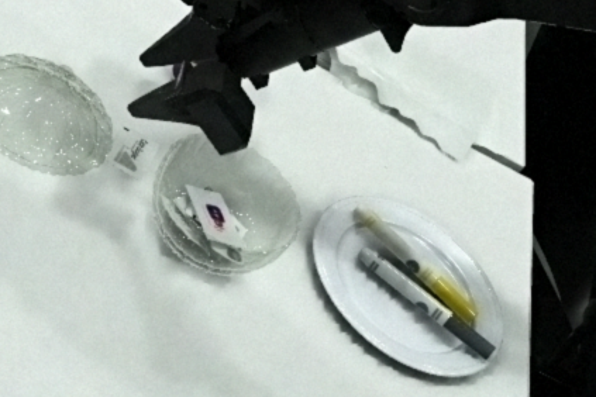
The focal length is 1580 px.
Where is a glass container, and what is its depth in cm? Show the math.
Location: (195, 159)
Edges: (152, 186), (299, 231)
Apparent span = sqrt((299 - 152)**2 + (231 - 186)**2) = 154 px
True span ~ 12.4 cm
Depth = focal length * true span / apparent span = 1580 * 12.4 / 154 = 127.2 cm
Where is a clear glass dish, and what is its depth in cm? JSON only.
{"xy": [0, 90], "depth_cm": 126.1}
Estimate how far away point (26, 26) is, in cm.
136.4
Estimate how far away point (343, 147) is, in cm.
145.7
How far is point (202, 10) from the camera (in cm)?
113.5
